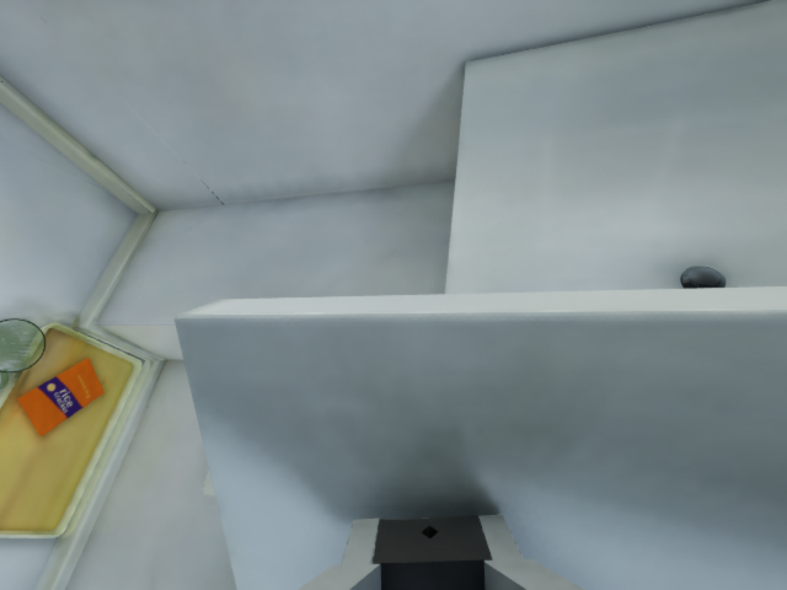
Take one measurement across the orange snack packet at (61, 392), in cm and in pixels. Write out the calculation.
Physical size ≈ 8.2 cm
Opposite edges: (52, 378), (74, 413)
Size in the image = sqrt((74 - 52)^2 + (413 - 378)^2) = 41 px
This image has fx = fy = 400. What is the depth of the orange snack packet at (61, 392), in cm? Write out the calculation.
Distance from the camera = focal length * physical size / size in the image = 400 * 8.2 / 41 = 80.0 cm
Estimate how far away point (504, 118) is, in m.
0.465
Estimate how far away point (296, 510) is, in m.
0.096
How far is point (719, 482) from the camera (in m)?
0.067
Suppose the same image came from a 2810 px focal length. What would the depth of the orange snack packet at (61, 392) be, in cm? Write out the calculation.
Distance from the camera = focal length * physical size / size in the image = 2810 * 8.2 / 41 = 562.0 cm
